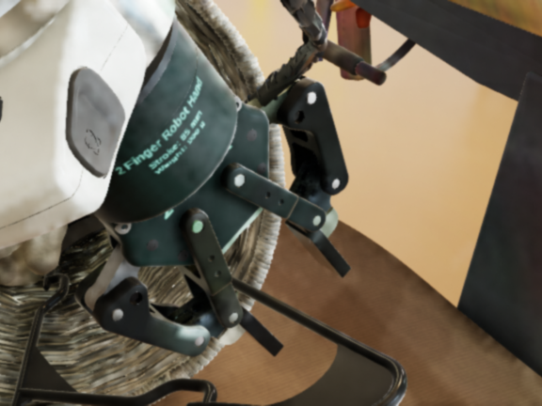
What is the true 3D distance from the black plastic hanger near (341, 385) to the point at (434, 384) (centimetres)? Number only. 21.4
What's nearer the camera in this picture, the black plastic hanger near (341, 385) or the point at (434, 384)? black plastic hanger near (341, 385)
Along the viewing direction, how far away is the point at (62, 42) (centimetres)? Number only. 24.0
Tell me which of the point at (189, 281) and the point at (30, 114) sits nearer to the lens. point at (30, 114)
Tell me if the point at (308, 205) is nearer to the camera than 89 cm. Yes.
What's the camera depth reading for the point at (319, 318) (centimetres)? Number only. 62.4
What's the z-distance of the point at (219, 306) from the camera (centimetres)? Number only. 37.1
